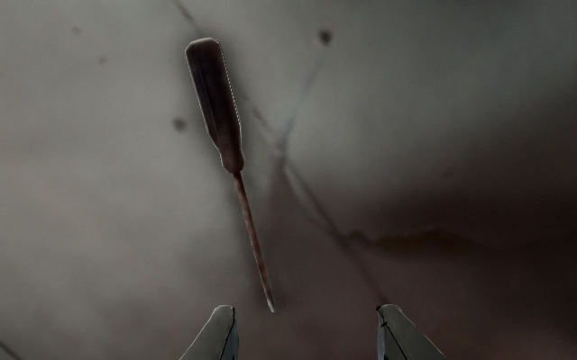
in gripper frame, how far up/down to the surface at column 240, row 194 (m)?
down: 0.013 metres
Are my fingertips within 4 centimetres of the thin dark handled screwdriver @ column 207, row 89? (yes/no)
no
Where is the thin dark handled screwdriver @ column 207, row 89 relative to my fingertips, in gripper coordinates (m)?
left: 0.036 metres, then up: 0.036 metres, then forward: 0.086 metres
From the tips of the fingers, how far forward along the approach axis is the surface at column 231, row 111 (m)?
roughly 0.089 metres
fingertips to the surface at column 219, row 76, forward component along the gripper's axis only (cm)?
roughly 8.9 centimetres
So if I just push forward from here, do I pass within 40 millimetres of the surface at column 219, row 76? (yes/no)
no
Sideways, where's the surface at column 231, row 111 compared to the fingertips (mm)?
left: 28 millimetres
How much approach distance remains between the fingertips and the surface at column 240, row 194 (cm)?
roughly 9.1 centimetres
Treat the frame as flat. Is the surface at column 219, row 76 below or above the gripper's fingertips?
above
